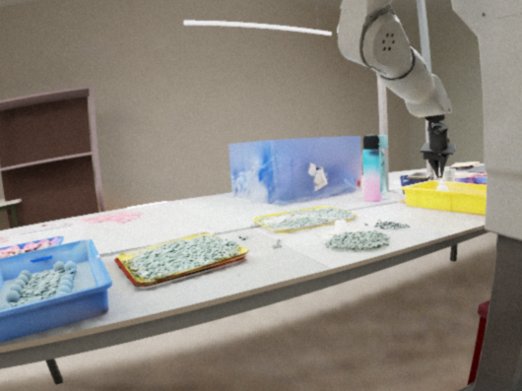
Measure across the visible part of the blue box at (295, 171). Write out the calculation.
True span ≈ 24.0 cm
Edges: (293, 139), (297, 202)
Apparent span = √((297 - 293)² + (202 - 139)²) = 63 px
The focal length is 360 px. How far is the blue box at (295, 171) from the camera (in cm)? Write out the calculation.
Depth = focal length · true span / apparent span = 360 · 24.0 / 63 = 137.1 cm
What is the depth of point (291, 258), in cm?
73.0
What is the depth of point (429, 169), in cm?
160.2
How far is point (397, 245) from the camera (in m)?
0.77
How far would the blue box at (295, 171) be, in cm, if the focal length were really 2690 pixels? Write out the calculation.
Depth = focal length · true span / apparent span = 2690 · 24.0 / 63 = 1024.8 cm
